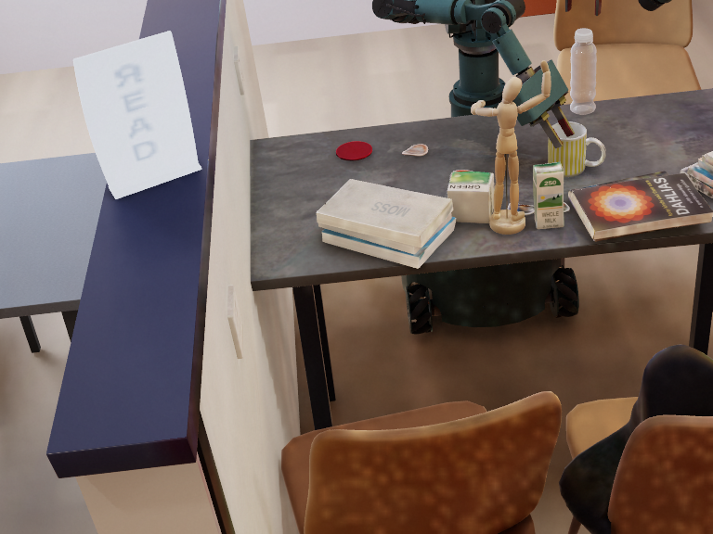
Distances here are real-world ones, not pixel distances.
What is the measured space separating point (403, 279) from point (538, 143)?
83.3 centimetres

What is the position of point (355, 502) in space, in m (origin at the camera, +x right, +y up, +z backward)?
(-0.002, -0.370, -1.735)

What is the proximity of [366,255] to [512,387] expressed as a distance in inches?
35.93

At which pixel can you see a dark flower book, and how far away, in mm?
(612, 219), 2120 mm

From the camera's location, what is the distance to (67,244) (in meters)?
2.319

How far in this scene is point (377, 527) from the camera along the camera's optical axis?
5.941 ft

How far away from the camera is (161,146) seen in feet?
5.333

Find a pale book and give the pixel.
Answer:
[409, 212]

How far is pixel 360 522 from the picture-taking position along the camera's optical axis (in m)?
1.801

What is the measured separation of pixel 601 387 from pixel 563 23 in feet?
4.198

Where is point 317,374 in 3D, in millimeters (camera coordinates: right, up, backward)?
(-82, -229, -2354)

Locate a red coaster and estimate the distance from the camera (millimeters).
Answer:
(356,147), 2533 millimeters

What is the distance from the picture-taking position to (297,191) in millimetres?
2408

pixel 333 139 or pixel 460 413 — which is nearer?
pixel 460 413

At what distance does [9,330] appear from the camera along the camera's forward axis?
3.343 m

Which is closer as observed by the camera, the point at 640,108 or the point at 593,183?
the point at 593,183

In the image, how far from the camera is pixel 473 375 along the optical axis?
2.982 meters

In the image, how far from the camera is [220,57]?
2.050 metres

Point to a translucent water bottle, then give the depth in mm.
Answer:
(585,83), 2522 mm

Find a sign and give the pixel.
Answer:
(151, 95)

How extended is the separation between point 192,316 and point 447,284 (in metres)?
1.701

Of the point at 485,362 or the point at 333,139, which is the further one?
the point at 485,362
